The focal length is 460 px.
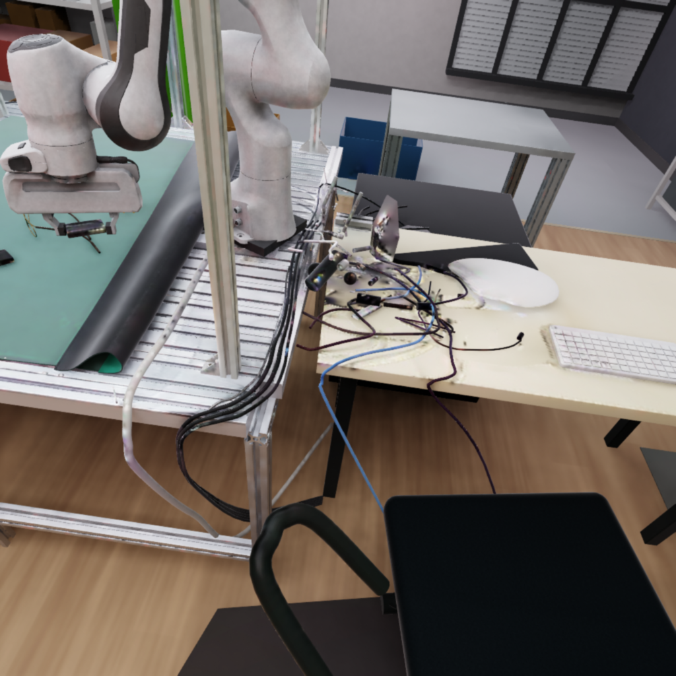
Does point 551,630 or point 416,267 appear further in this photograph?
point 416,267

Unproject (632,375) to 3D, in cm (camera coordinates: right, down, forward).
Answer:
(59.2, 7.5, 91.6)

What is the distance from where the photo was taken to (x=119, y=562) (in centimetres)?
124.2

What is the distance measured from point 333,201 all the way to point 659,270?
104.1 cm

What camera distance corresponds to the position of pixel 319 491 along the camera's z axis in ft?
4.76

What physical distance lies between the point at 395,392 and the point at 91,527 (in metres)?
1.10

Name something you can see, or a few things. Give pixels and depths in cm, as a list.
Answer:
- small white keyboard (598,352): 95.1 cm
- black rectangular block (74,228): 81.0 cm

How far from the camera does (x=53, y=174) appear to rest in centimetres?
70.6

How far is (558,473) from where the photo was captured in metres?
1.59

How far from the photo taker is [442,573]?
0.87 m

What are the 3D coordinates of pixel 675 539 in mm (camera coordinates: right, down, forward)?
(1076, 640, 1454)

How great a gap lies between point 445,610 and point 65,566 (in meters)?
1.01

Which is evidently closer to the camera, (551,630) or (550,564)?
(551,630)

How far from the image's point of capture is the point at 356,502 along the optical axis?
56.63 inches

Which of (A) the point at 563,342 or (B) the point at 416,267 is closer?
(A) the point at 563,342

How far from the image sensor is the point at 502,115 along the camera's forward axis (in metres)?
2.13

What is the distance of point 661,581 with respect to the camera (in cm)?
135.2

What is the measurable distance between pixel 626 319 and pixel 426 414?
0.81 m
